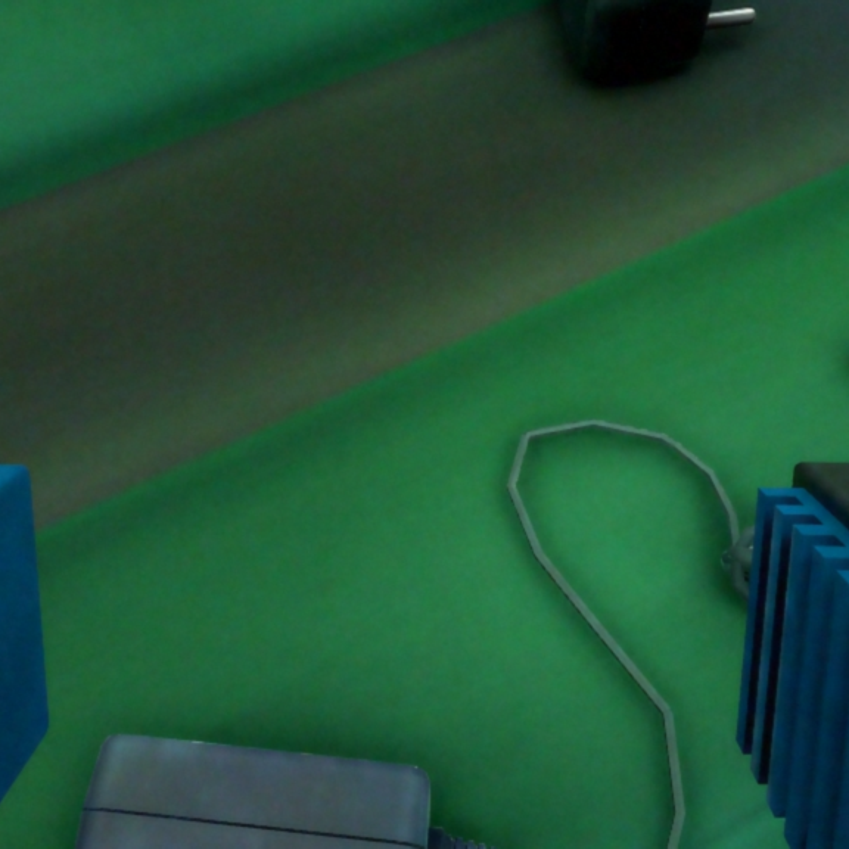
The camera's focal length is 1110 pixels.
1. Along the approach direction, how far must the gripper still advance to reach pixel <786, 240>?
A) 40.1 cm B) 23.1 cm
B)
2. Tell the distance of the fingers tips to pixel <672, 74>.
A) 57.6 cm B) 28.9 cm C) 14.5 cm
B)
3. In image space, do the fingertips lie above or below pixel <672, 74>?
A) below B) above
A)
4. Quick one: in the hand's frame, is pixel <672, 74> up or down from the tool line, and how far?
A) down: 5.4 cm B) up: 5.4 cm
B)
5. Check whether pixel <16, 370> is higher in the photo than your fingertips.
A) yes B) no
A)
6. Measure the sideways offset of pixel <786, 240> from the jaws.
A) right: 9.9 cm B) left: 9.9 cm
A)
